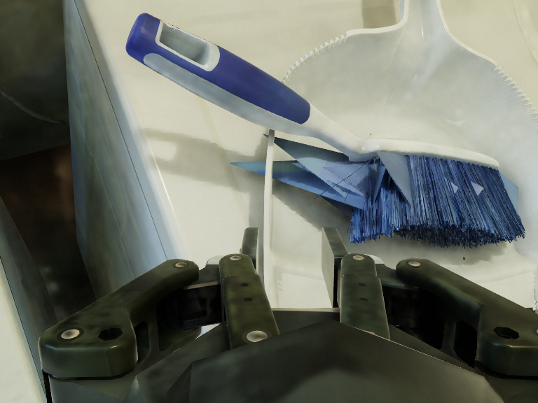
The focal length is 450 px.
1. Should you shift left or right to be lined up with the point at (x=196, y=196)? Format: JSON
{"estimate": "left"}
2. Should you shift left or right to be lined up with the point at (x=187, y=103)? Format: JSON
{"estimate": "left"}
3. Should you shift left or right to be lined up with the point at (x=178, y=107)? Format: JSON
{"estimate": "left"}
